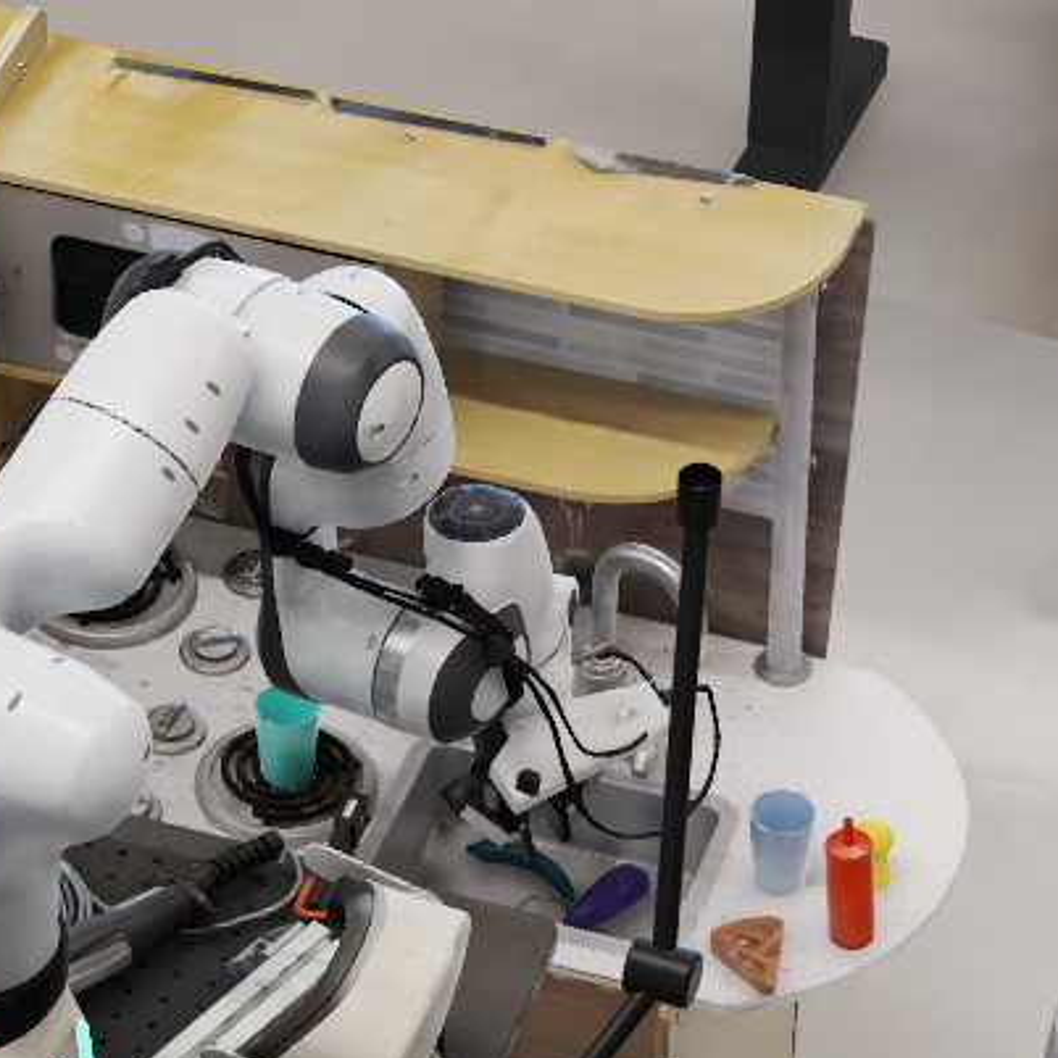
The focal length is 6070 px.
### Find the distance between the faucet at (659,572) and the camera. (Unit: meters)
4.38

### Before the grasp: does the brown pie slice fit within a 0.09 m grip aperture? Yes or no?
yes

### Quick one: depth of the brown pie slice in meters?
4.33

